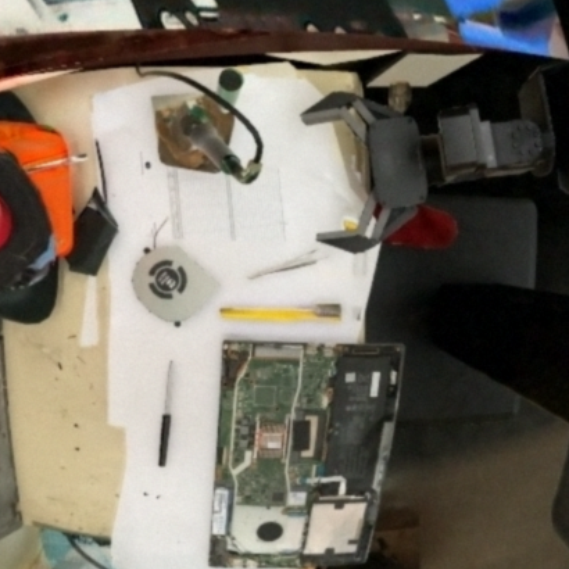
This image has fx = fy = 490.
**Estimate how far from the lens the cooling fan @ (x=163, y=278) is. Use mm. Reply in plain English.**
Depth: 559 mm.

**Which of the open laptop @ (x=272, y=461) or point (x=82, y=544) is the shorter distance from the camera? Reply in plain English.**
Should be the open laptop @ (x=272, y=461).

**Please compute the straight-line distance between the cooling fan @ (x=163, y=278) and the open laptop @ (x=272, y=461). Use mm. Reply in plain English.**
Just about 260 mm.

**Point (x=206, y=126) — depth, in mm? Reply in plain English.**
454 mm from the camera.

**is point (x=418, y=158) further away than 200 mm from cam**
Yes

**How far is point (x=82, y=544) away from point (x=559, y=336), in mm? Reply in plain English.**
Roughly 836 mm in a straight line.

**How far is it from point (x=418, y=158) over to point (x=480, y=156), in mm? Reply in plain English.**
Around 107 mm, point to point.

